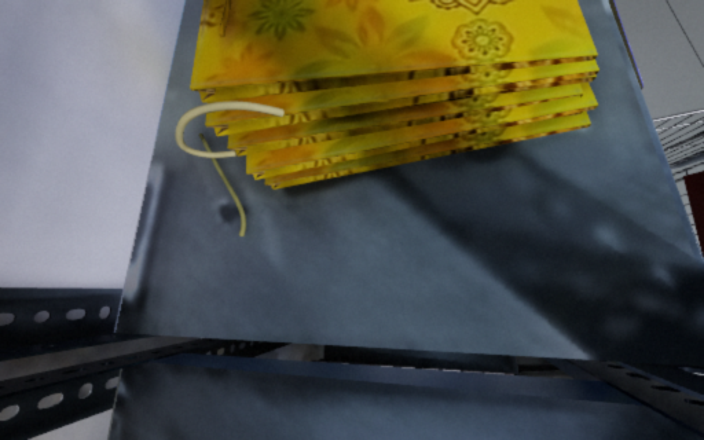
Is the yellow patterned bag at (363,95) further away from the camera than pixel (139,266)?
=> No.
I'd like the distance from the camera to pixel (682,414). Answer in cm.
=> About 9.9 cm.
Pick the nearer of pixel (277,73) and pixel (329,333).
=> Pixel (277,73).
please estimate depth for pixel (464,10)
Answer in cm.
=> About 13.7 cm.
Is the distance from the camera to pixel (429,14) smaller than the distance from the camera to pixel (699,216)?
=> Yes.
